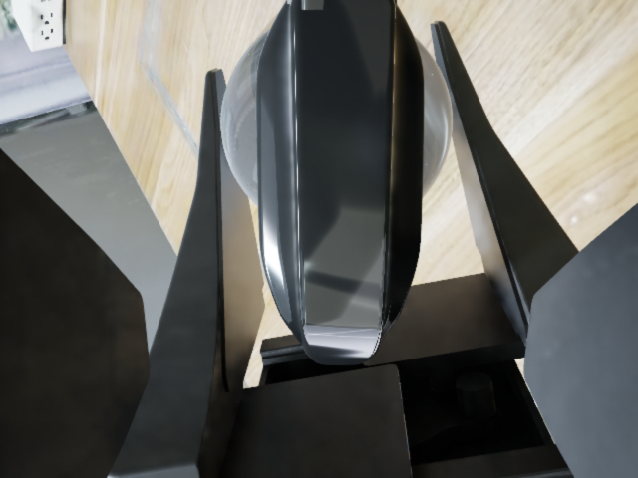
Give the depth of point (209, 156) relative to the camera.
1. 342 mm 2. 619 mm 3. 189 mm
3

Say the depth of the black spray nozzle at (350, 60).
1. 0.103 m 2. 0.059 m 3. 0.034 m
1

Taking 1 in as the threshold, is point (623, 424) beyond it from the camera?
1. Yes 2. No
1

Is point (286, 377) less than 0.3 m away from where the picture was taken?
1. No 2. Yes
2

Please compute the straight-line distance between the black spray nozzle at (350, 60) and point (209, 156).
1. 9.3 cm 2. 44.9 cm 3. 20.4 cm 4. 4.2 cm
1

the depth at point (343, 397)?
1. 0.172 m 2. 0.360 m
1

